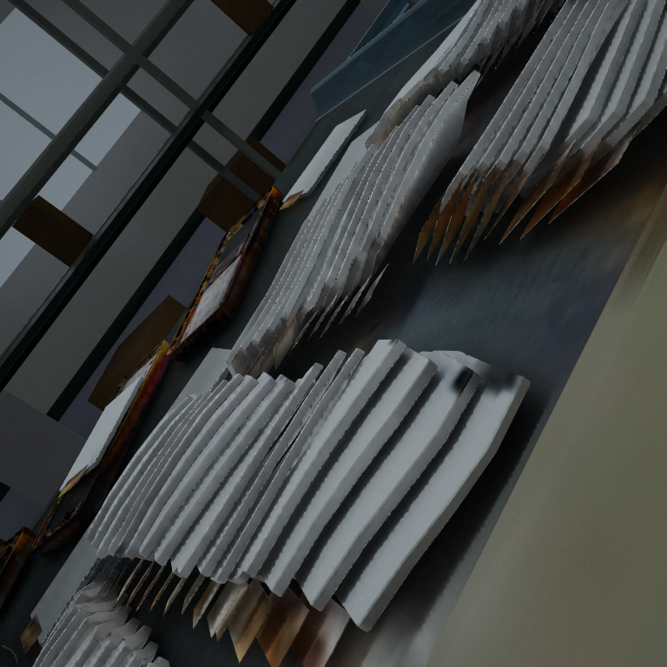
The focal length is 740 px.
Does the camera see the orange phone case seen at (x=206, y=311) at a greater distance than the spot at pixel (x=650, y=577)?
=> Yep
Which one's nearer, the spot at pixel (x=624, y=122) or the spot at pixel (x=394, y=198)?
=> The spot at pixel (x=624, y=122)
Given 9.8 inches, is the spot at pixel (x=663, y=353) nearer the camera than that?
=> Yep
Which is nearer to us in this shot, the spot at pixel (x=154, y=393) or the spot at pixel (x=586, y=40)?
=> The spot at pixel (x=586, y=40)
